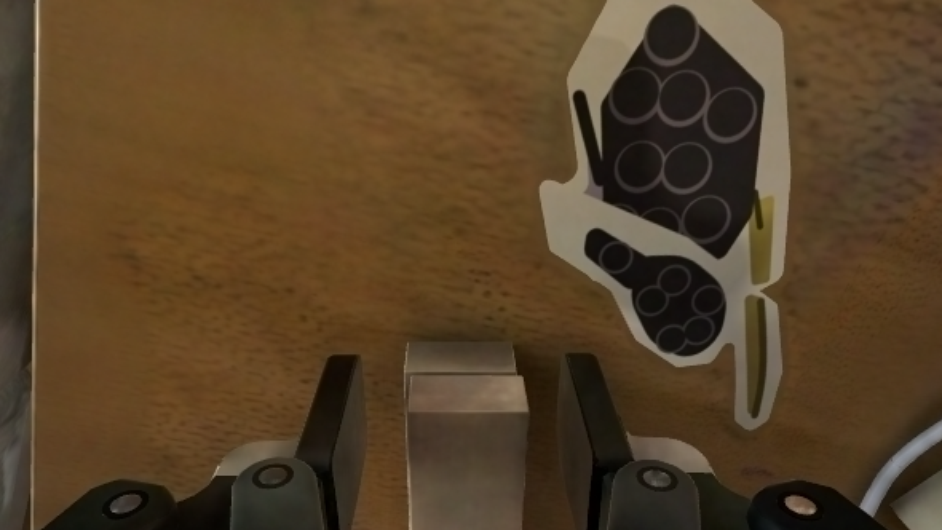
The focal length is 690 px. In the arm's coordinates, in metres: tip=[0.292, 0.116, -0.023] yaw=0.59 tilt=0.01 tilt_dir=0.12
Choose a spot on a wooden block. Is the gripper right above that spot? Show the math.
Wooden block: at (455, 359)
Spot straight below the gripper: (462, 382)
Offset right in the image ≈ -0.001 m
Offset up in the image ≈ 0.002 m
Image right, in the arm's axes = (cos(yaw), sin(yaw)) = (cos(0.59), sin(0.59)) = (0.831, 0.556)
Image up, in the arm's axes = (-sin(yaw), cos(yaw)) = (-0.556, 0.831)
Move = offset right * image right + offset up * image up = -0.001 * (0.831, 0.556) + 0.002 * (-0.556, 0.831) = (-0.002, 0.001) m
Target = tip + move = (0.292, 0.116) + (-0.002, 0.001) = (0.290, 0.117) m
Distance to move = sqrt((-0.002)^2 + 0.001^2) = 0.002 m
Lined up (within 0.02 m)? 0.002 < 0.02, so yes
